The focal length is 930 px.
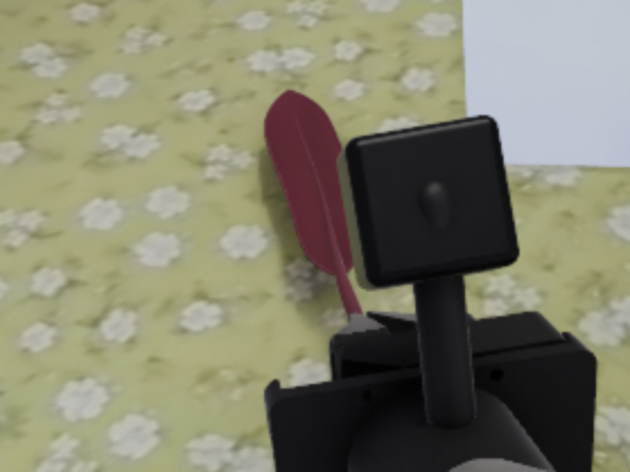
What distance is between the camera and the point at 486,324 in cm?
32.1

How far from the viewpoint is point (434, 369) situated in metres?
0.270

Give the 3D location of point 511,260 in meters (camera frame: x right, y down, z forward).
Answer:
(0.052, 0.008, 0.265)

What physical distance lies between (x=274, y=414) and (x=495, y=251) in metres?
0.082

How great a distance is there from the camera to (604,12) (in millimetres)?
592

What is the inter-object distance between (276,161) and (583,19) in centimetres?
22.1

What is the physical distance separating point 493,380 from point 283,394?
2.55 inches

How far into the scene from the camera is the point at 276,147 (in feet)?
1.584

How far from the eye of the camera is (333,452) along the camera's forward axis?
0.298 metres

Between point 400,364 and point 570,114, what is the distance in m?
0.272

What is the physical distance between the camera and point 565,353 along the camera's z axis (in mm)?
300

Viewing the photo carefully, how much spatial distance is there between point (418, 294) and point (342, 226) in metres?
0.177

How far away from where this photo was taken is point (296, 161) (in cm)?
47.5

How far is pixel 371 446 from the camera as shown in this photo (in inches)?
11.27

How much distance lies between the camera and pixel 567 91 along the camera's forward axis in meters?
0.547

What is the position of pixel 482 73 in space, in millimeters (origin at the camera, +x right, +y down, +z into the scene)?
(91, -88, 556)

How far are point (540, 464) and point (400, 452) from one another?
38 millimetres

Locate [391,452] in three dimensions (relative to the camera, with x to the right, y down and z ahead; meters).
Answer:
(0.023, 0.064, 0.275)
